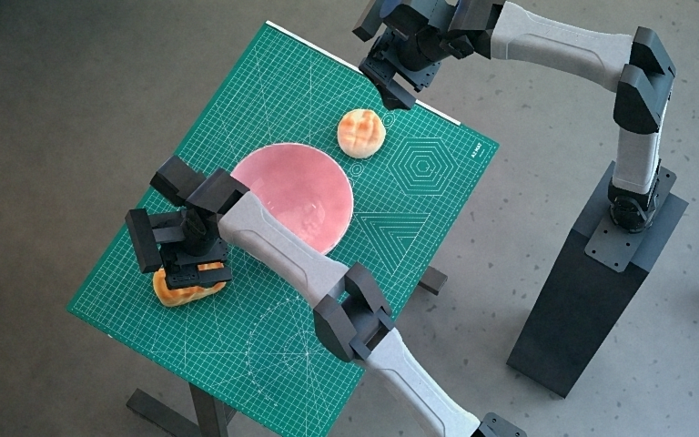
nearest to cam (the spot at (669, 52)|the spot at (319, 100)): the spot at (319, 100)
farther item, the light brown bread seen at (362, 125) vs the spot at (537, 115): the spot at (537, 115)
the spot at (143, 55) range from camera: 3.24 m
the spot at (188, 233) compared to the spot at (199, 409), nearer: the spot at (188, 233)
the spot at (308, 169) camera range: 2.30 m
